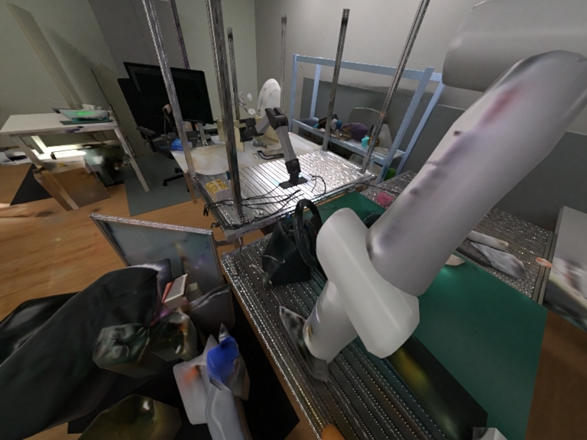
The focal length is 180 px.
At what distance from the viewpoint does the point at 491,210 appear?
49.38 inches

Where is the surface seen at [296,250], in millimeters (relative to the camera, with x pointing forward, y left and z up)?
(669, -13, -113)

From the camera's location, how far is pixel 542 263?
0.896 metres

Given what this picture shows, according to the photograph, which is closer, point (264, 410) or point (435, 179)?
point (435, 179)

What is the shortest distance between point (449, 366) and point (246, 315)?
109.1 centimetres

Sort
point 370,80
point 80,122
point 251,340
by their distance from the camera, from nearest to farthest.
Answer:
point 251,340 < point 80,122 < point 370,80

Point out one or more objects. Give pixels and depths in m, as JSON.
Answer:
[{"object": "yellow tissue pack", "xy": [225, 193], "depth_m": 1.004}, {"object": "steering wheel", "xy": [292, 271], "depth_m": 0.688}, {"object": "white tube", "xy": [472, 235], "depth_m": 0.979}]

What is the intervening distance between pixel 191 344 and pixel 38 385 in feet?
1.342

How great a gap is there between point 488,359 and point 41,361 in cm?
143.3

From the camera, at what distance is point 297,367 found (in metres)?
0.525

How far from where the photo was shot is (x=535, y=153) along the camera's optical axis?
215 millimetres

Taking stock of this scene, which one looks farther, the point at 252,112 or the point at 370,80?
the point at 370,80

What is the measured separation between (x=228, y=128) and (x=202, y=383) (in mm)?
983

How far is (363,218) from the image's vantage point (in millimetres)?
1057

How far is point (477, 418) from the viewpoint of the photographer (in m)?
0.466

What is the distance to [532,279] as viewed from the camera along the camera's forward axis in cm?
83.5

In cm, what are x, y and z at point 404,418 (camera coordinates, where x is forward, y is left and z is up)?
(47.1, -28.7, -51.3)

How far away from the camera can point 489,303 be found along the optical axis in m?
0.724
